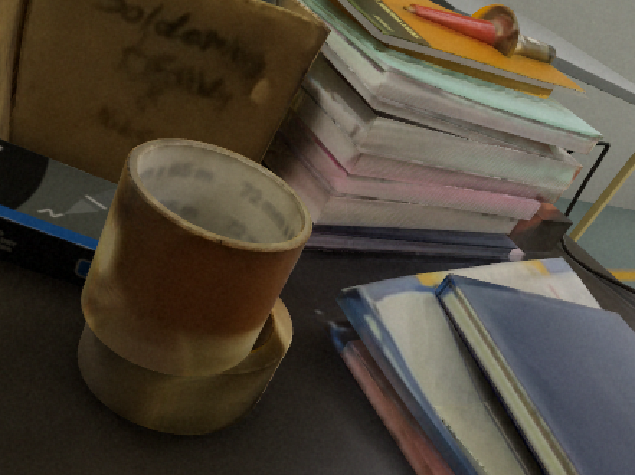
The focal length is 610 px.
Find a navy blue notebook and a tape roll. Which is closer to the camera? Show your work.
Navy blue notebook: pixel (604, 458), depth ≈ 36.3 cm
Tape roll: pixel (189, 252), depth ≈ 24.1 cm
Comparison: 24.1 < 36.3
Closer: tape roll
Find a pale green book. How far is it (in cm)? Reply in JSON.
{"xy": [475, 104], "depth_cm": 49.9}
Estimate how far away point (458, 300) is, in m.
0.428
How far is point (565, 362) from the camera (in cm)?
43.2
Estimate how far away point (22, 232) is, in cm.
33.6
